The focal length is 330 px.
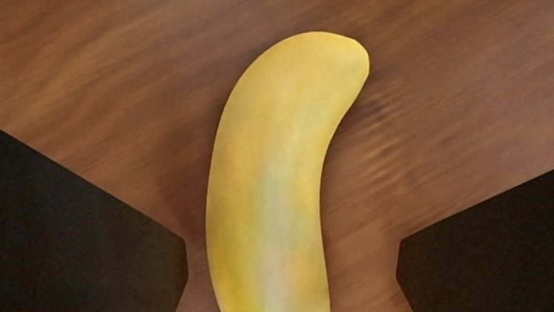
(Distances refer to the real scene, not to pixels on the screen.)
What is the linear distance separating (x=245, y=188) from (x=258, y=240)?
1.1 cm

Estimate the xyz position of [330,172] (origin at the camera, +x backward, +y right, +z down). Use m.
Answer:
(-0.102, 0.017, 0.005)

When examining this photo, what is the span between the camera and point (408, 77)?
10.8cm

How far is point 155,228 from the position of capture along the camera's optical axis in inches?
2.49

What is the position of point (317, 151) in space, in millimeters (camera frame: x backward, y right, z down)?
(-80, 10, -1)

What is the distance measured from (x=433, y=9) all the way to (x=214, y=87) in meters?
0.079

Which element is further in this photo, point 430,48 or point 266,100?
point 430,48

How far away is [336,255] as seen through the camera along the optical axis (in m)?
0.099

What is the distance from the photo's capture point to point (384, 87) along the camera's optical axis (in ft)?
0.351

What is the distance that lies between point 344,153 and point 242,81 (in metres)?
0.041

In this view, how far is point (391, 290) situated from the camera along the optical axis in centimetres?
9.8

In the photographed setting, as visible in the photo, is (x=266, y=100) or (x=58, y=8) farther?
(x=58, y=8)

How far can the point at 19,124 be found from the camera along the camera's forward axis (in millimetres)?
102

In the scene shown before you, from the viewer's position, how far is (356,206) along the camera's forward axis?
0.332ft

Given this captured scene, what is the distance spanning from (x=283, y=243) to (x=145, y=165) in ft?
0.178

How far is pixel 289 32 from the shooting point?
0.109m
